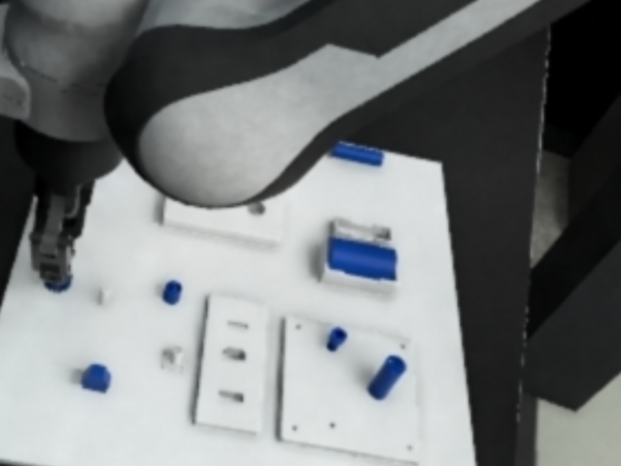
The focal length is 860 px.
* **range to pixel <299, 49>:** 14 inches
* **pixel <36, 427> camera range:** 23 inches
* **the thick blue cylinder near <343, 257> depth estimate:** 29 inches
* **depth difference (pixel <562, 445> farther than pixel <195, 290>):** 25 inches
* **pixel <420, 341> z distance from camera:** 29 inches
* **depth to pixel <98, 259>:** 27 inches
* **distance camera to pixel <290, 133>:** 15 inches
